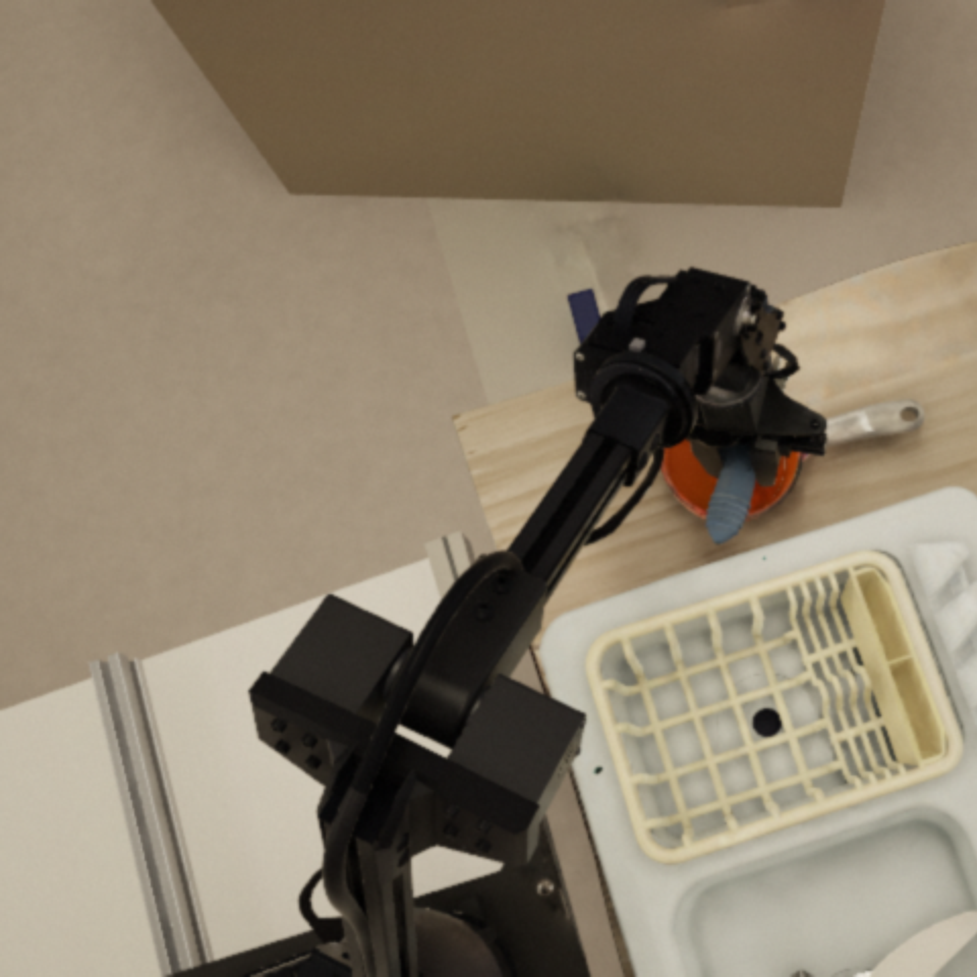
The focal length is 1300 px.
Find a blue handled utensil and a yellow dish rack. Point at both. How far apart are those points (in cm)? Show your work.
Blue handled utensil: pixel (727, 513), depth ≈ 74.0 cm
Yellow dish rack: pixel (906, 648), depth ≈ 73.2 cm
Difference across the image ≈ 12.5 cm
Depth difference = 74.0 − 73.2 = 0.8 cm
Distance = √(difference across the image² + depth difference²) = √(12.5² + 0.8²) = 12.5 cm
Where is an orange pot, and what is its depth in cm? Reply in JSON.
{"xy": [859, 424], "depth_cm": 82.4}
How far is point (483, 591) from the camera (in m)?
0.474
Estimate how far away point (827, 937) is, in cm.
75.2
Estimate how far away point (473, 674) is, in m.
0.449
